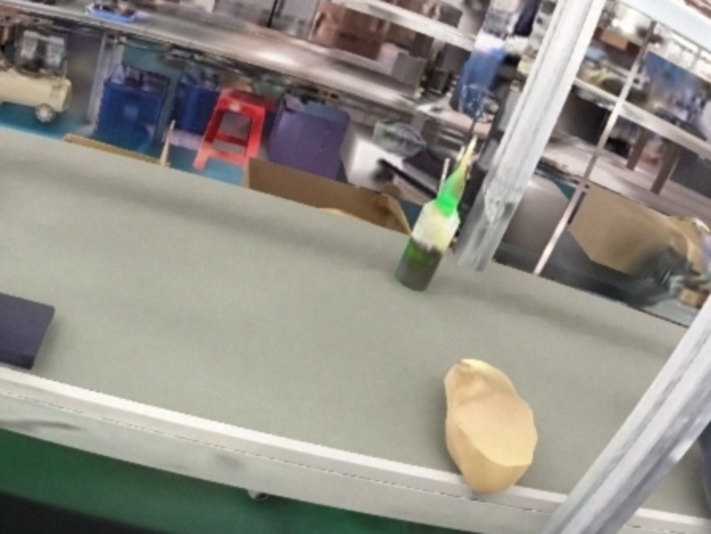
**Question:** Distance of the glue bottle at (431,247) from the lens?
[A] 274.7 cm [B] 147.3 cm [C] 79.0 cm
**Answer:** C

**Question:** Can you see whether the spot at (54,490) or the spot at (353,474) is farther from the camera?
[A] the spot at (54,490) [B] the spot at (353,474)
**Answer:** A

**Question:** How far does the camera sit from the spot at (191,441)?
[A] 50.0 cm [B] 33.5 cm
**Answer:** A

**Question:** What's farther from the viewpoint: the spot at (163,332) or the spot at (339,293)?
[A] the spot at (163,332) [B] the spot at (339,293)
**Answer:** B

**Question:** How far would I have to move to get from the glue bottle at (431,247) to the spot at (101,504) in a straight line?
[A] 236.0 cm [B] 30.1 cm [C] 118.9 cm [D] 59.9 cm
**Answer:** D

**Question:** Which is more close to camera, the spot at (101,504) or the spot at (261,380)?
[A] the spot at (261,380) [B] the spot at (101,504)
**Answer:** A

